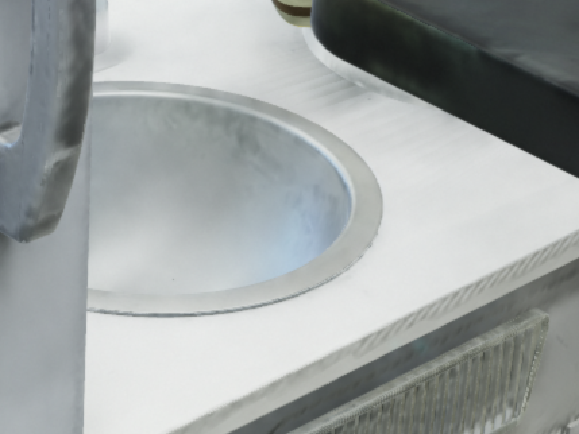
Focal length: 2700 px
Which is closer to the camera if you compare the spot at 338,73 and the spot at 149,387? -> spot at 149,387
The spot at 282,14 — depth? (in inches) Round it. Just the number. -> 39
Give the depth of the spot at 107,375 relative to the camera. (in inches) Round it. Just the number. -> 33
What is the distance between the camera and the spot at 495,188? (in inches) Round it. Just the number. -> 38
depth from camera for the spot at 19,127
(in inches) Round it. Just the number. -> 28
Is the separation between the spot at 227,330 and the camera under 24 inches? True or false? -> False.
